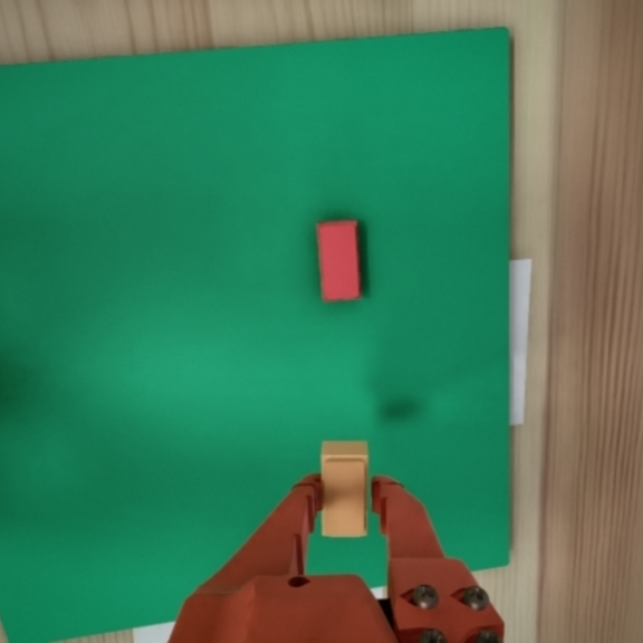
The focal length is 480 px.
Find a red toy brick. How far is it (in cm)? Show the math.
Position in the image: (342, 249)
Edges: (336, 220), (342, 300)
Size in the image = sqrt((342 - 336)^2 + (300 - 220)^2) = 80 px
Actual size: about 3.2 cm
Depth = focal length * actual size / size in the image = 480 * 3.2 / 80 = 19.2 cm
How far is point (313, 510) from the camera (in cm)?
15.7
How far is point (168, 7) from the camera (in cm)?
18.0
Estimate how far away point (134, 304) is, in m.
0.20
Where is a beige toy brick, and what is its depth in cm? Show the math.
Position in the image: (346, 498)
Edges: (344, 441), (344, 536)
Size in the image = 536 - 441 = 95 px
Actual size: about 3.3 cm
Depth = focal length * actual size / size in the image = 480 * 3.3 / 95 = 16.7 cm
